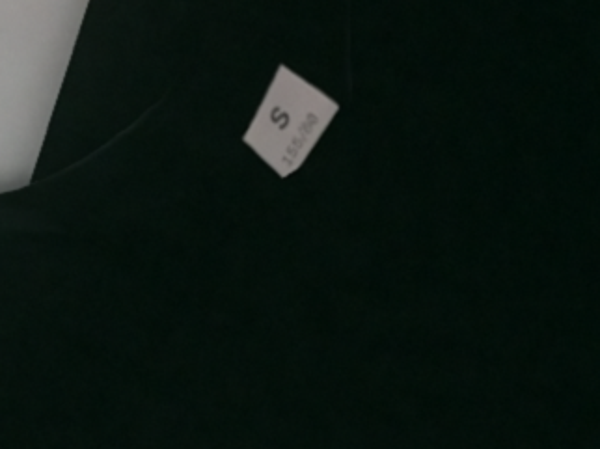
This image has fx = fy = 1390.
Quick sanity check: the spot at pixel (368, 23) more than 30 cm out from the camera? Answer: Yes.
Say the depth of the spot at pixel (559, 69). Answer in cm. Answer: Around 37.7 cm.
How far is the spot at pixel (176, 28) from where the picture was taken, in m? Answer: Around 0.352 m.
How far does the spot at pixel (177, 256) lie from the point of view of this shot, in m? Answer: Around 0.323 m.
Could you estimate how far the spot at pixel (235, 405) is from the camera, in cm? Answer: Around 31.6 cm.
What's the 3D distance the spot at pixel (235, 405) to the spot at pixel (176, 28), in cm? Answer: Around 9.9 cm.
